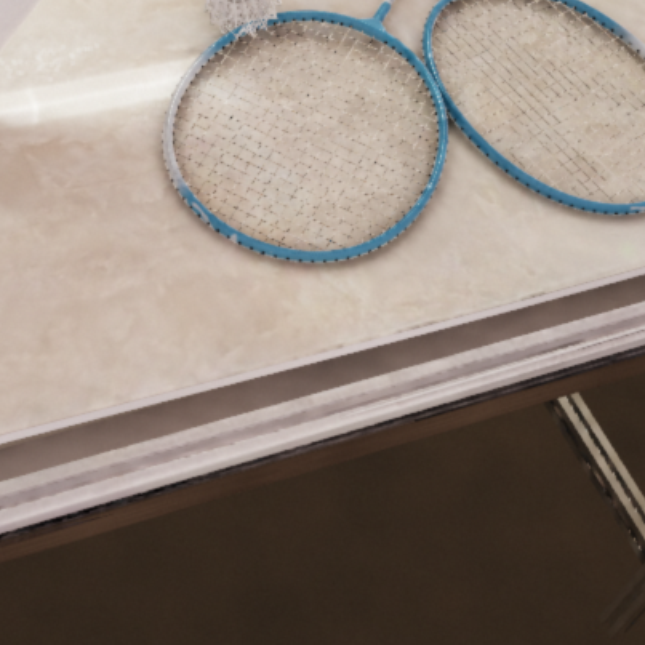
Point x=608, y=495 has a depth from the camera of 188 cm.
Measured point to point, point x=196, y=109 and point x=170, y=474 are 30 cm apart.
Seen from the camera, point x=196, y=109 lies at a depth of 121 cm.
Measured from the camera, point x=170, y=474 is 104 cm away.
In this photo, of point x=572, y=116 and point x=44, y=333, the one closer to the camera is point x=44, y=333.
